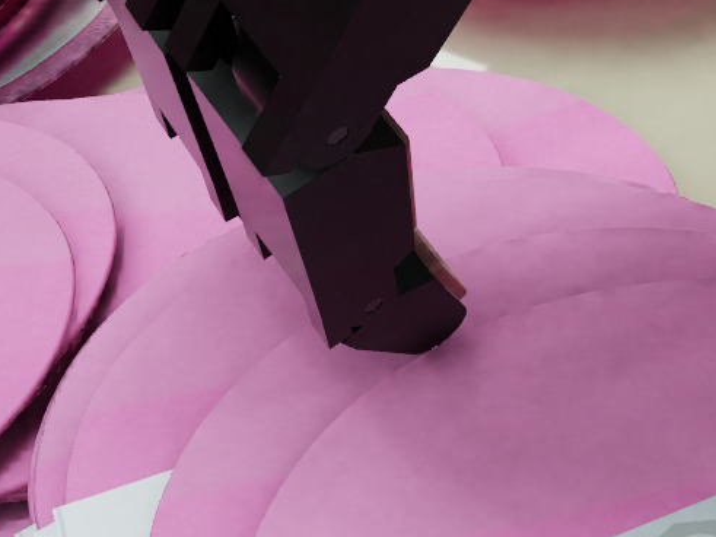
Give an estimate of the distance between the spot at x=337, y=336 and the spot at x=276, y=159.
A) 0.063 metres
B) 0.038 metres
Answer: A) 0.063 metres
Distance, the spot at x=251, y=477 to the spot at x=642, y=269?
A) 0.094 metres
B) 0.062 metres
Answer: A) 0.094 metres
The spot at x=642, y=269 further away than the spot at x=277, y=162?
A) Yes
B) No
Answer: A) Yes
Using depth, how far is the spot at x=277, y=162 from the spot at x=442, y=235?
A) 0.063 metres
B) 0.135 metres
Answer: B) 0.135 metres
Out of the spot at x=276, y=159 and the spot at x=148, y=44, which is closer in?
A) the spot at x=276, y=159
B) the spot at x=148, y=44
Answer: A) the spot at x=276, y=159
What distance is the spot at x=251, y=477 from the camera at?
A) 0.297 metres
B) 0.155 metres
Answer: A) 0.297 metres
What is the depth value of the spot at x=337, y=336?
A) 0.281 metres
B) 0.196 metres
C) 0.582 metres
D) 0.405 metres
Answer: A) 0.281 metres
